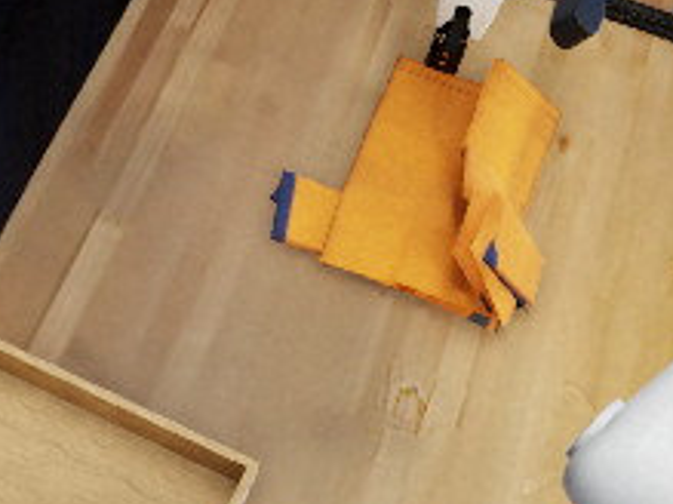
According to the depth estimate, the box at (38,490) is 1.1 m from the camera.
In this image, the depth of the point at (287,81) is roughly 1.4 m.
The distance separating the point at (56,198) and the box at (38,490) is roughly 0.3 m.
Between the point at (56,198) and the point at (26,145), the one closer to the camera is the point at (56,198).
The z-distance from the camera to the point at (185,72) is 1.4 m.
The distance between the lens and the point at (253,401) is 1.2 m.
